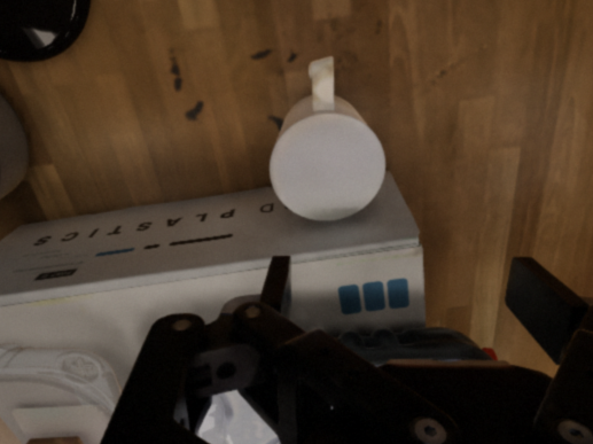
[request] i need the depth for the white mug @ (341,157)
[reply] 240 millimeters.
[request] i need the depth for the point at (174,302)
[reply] 258 millimeters.
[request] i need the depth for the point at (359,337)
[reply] 241 millimeters.
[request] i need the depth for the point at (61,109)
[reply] 312 millimeters.
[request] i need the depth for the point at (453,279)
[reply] 387 millimeters.
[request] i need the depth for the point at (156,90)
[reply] 303 millimeters.
